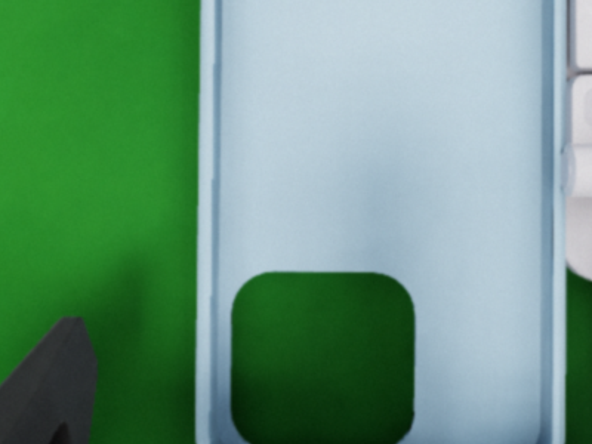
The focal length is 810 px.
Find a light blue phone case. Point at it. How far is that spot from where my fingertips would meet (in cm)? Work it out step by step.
Where the fingertips would meet: pixel (376, 339), depth: about 12.8 cm
Light blue phone case: pixel (317, 31), depth: about 17.0 cm
Forward = object depth - fingertip depth = 17.0 - 12.8 = 4.2 cm
Right of the fingertips: about -1.0 cm
Down from the fingertips: about -5.5 cm
Straight-line distance = sqrt(forward^2 + right^2 + down^2) = sqrt(4.2^2 + (-1.0)^2 + (-5.5)^2) = 7.0 cm
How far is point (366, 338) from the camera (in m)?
0.17
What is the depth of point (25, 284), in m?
0.17
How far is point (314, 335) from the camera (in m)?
0.17
